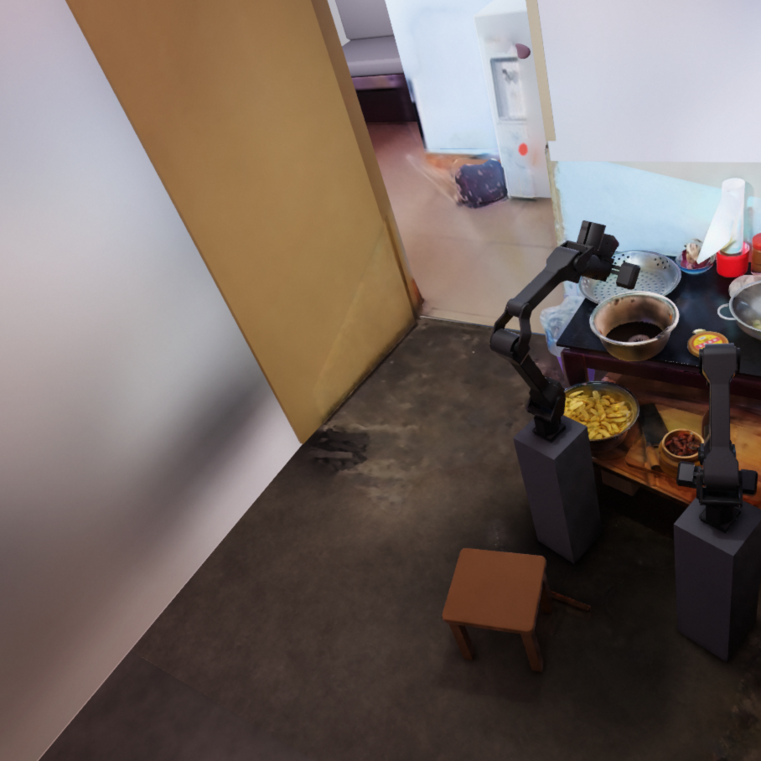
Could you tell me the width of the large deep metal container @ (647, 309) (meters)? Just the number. 0.23
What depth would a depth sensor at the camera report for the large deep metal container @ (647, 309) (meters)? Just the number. 2.06
